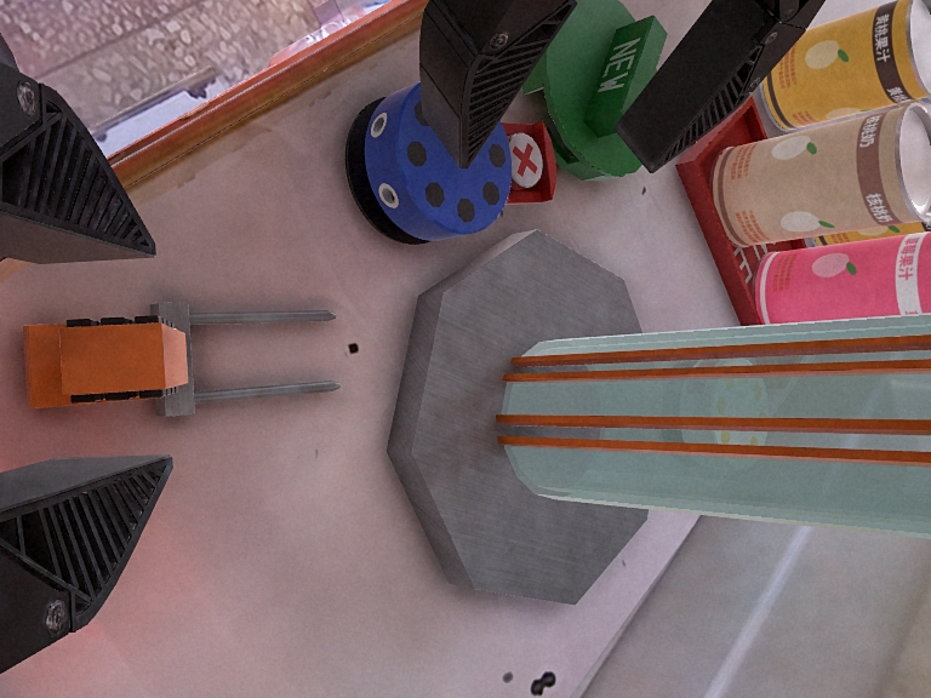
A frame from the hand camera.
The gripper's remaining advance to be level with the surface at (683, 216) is three hundred fourteen millimetres.
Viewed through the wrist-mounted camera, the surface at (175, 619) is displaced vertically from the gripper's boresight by eighty-five millimetres down.
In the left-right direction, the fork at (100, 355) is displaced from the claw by nine millimetres to the left.
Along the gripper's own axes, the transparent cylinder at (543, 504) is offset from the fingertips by ninety-nine millimetres to the right, sixty-five millimetres down and one hundred ninety-three millimetres forward.
